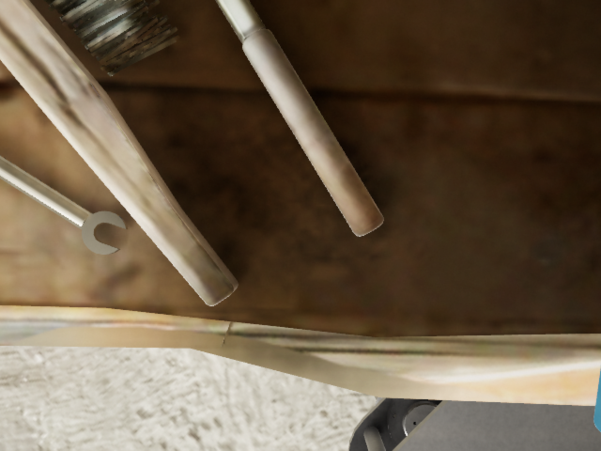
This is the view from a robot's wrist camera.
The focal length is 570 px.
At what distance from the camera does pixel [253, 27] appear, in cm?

About 26.4 cm.

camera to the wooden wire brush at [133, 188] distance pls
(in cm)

Estimated at 25.4 cm.

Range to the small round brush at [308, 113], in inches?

The camera is 10.3 in from the small round brush at [308, 113].

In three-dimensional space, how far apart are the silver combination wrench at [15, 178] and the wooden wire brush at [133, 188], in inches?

Looks like 2.5 in.

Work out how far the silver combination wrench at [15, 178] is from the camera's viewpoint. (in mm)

I'd estimate 269 mm.

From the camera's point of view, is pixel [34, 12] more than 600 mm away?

No

